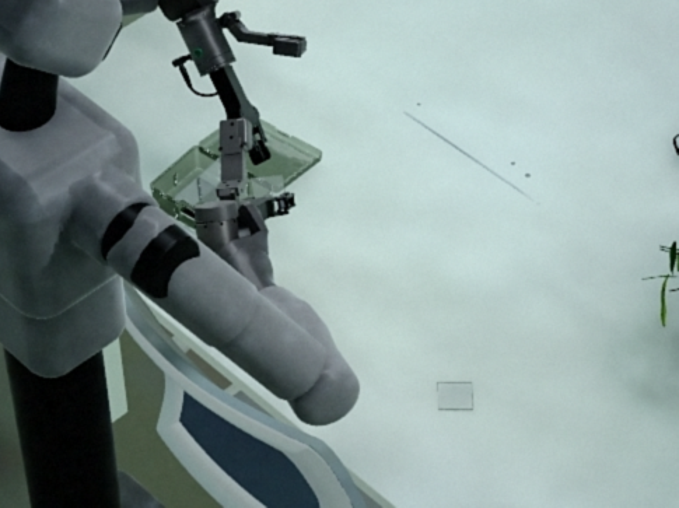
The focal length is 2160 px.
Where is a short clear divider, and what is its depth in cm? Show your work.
Location: (451, 392)
Edge pixels: (438, 396), (473, 396)
Apparent size = 473 - 438 = 35 px
Physical size ~ 4.9 cm
Distance from the camera = focal length * physical size / apparent size = 2160 * 4.9 / 35 = 302.4 cm
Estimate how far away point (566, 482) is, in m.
2.905
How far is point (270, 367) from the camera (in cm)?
255.3
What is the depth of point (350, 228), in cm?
326.0
